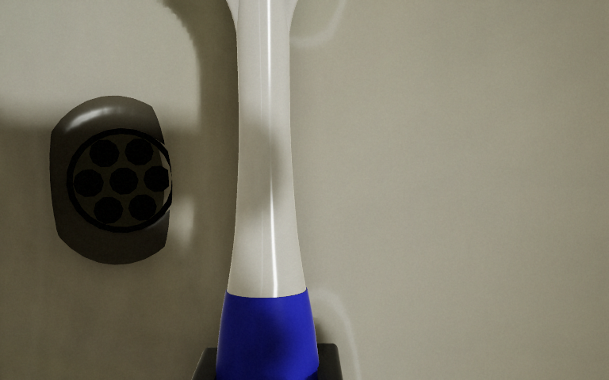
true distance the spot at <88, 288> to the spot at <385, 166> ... 4.4 inches
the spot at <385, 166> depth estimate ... 7.2 inches
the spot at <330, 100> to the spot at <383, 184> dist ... 1.4 inches
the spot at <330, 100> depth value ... 7.1 inches
